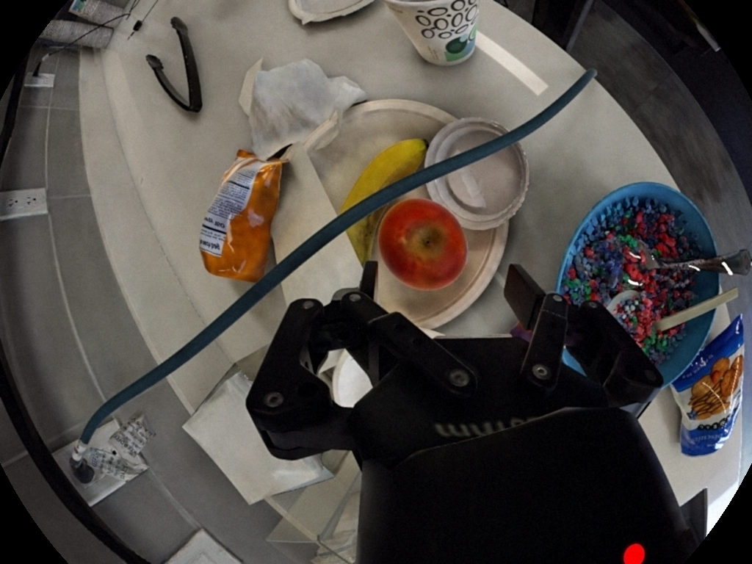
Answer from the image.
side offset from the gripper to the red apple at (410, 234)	0.7 in to the left
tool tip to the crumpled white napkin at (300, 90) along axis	6.0 in
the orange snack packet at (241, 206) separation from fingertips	7.9 in
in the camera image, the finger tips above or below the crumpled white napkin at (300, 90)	below
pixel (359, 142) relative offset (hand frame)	2.4 in to the left / 2.8 in up / 5.7 in forward
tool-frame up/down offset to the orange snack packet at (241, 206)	0.7 in up
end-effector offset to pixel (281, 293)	6.2 in to the left / 3.8 in down / 5.1 in forward
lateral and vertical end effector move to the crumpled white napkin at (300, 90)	4.8 in to the left / 5.2 in up
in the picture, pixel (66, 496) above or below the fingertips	below
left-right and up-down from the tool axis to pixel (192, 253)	13.0 in to the left / 2.7 in down
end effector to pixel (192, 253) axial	7.6 in
